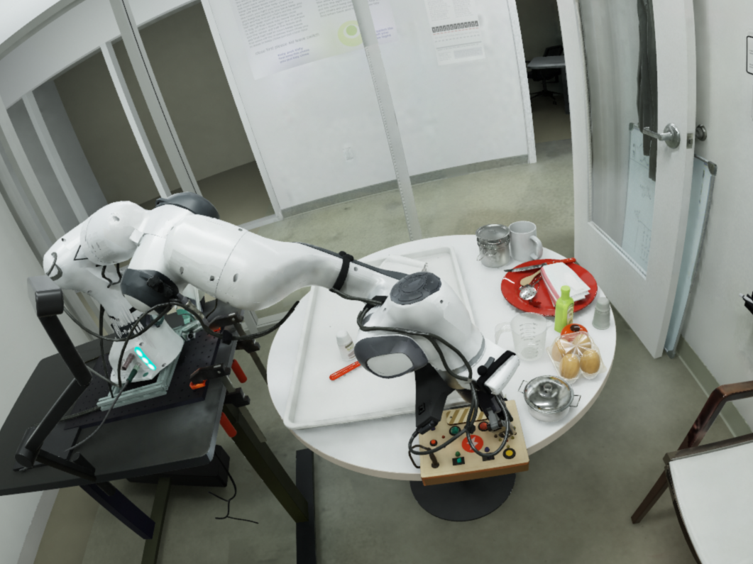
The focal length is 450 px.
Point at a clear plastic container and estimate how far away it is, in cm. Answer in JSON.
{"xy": [526, 325], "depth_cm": 96.0}
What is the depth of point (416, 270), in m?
1.258
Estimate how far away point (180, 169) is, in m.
1.937
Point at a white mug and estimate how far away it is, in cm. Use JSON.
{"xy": [523, 235], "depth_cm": 118.3}
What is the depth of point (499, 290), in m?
1.165
